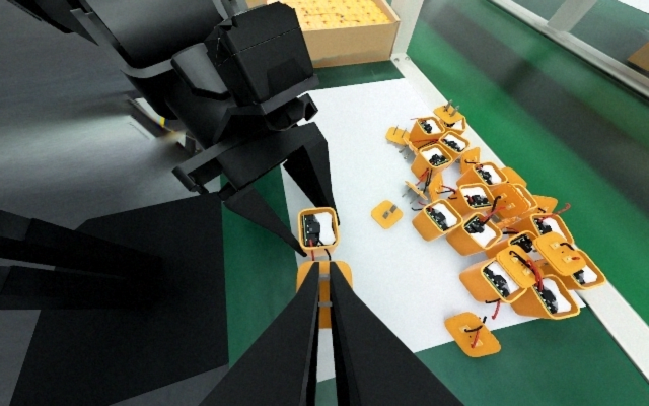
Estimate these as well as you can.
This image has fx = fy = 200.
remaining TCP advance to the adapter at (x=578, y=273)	2.0 inches
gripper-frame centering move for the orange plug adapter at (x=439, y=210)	Right: 4.9 inches, down: 0.7 inches
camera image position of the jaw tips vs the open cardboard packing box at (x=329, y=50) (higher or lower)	Lower
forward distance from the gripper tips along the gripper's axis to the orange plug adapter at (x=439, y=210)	4.0 inches
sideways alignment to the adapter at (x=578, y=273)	Right: 9.3 inches
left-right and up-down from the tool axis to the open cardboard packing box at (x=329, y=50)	Right: 0.6 inches, up: 7.0 inches
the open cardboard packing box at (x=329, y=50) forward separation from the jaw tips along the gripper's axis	14.6 inches
